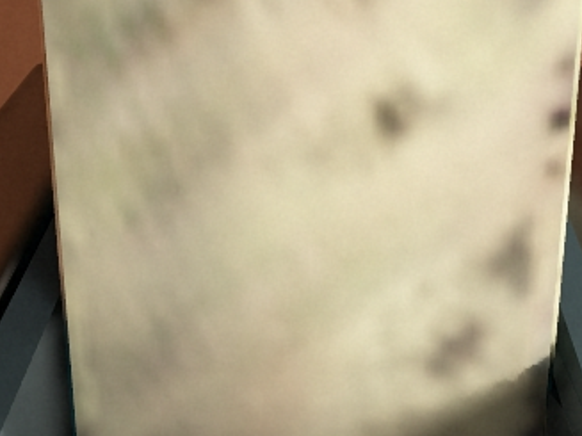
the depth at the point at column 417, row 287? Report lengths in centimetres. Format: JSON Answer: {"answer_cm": 5.4}
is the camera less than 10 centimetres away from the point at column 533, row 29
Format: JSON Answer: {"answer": true}
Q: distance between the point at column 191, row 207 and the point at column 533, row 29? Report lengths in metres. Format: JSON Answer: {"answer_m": 0.015}
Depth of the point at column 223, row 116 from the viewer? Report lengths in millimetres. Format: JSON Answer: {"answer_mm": 51}
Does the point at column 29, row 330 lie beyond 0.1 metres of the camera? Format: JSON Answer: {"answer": false}
